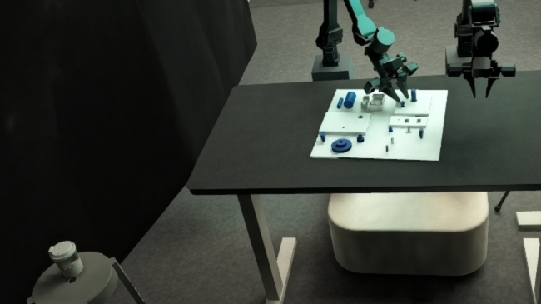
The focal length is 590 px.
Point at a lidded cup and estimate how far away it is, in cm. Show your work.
Location: (67, 261)
Endpoints: (59, 242), (72, 276)
Apparent size = sqrt((72 - 59)^2 + (276 - 242)^2) = 36 px
Physical size: about 13.0 cm
Depth = focal length * physical size / apparent size = 590 * 13.0 / 36 = 213.1 cm
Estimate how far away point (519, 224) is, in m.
2.590
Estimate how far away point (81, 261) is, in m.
2.109
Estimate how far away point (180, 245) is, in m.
2.828
